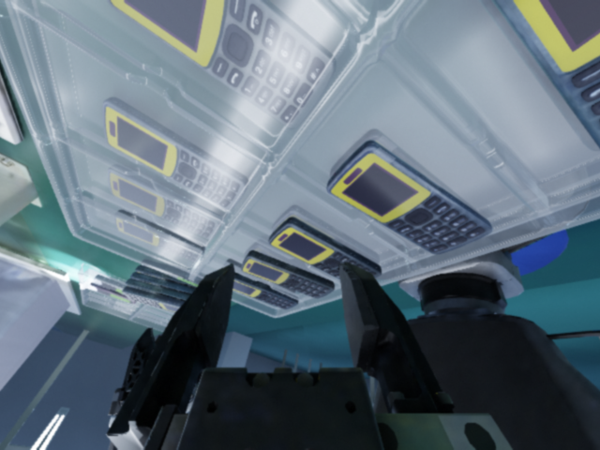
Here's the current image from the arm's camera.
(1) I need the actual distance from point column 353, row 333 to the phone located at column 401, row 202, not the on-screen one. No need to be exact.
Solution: 11 cm
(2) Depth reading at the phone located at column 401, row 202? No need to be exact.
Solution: 16 cm
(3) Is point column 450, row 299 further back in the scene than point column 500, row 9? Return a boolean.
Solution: true
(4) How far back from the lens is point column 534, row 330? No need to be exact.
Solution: 21 cm
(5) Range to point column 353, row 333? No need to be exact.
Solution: 9 cm
